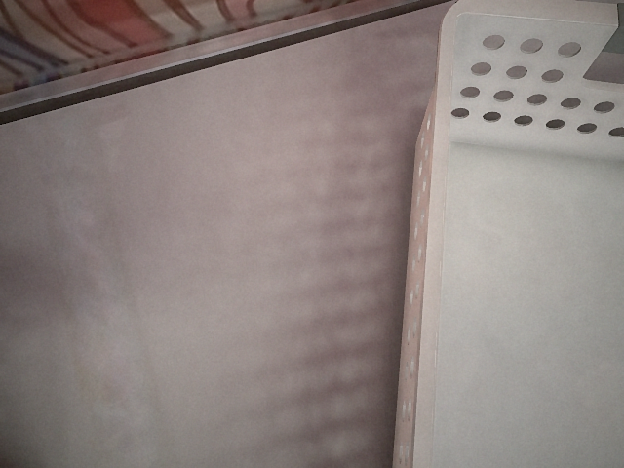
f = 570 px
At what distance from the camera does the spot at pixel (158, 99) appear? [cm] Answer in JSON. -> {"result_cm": 28.7}
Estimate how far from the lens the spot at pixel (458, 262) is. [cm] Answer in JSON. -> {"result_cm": 26.0}
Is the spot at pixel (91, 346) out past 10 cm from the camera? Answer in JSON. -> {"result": true}
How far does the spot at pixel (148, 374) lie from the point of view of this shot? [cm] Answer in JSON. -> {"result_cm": 24.2}
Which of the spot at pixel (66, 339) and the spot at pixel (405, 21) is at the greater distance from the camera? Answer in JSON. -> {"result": "spot at pixel (405, 21)"}
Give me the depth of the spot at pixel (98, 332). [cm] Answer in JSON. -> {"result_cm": 24.7}
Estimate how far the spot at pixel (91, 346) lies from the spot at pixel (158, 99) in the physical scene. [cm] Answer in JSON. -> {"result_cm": 12.5}
